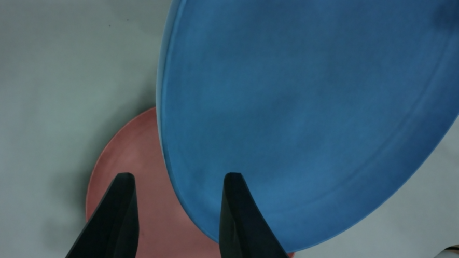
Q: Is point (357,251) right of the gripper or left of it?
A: right
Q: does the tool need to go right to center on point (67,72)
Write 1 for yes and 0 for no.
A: 0
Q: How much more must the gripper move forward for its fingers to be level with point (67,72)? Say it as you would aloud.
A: twenty-eight centimetres
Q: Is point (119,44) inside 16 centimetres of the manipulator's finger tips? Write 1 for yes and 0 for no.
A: 0
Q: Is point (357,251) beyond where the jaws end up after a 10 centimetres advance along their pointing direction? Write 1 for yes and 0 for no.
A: 1
